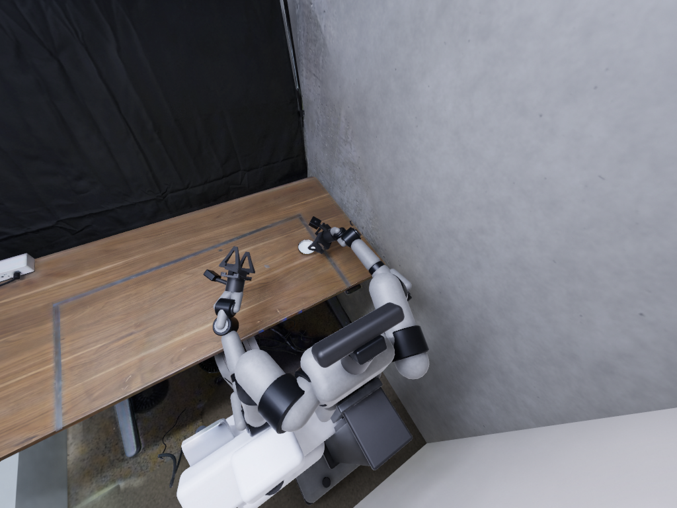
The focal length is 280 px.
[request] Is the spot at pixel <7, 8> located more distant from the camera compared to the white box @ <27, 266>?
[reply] Nope.
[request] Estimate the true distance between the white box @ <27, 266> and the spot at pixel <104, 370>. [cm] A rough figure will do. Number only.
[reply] 58
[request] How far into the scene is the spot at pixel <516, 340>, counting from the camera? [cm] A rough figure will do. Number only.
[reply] 83
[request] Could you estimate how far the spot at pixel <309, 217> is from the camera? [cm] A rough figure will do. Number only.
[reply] 145
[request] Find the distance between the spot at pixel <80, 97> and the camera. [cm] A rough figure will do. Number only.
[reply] 101
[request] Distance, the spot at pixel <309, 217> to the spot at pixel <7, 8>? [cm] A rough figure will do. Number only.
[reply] 114
